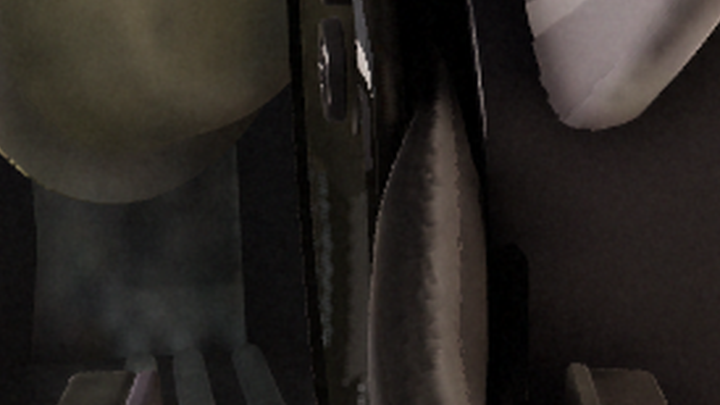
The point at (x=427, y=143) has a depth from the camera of 0.139 meters.
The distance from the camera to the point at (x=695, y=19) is 0.132 meters.
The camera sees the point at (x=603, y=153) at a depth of 0.146 meters.
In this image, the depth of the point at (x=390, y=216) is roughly 0.131 meters.
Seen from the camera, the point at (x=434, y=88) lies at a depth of 0.150 meters.
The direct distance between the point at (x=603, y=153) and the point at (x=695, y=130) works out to 0.010 meters.
